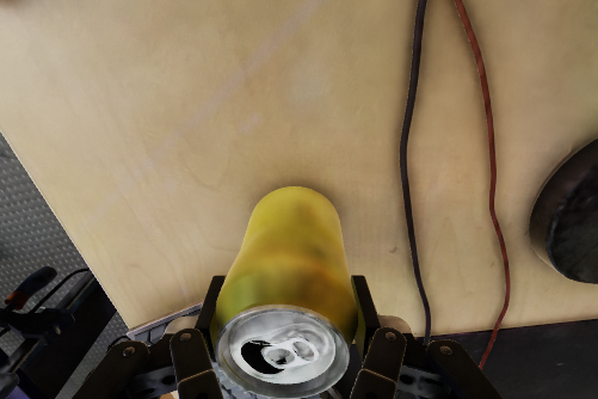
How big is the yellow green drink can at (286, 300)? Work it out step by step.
Physical size ≈ 12.2 cm
Edge pixels: (284, 398), (290, 186)
Size in pixels = √((290 − 284)² + (398 − 186)²) = 212 px
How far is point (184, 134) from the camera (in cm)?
20.1
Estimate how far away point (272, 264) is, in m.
0.123
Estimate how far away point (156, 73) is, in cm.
18.3
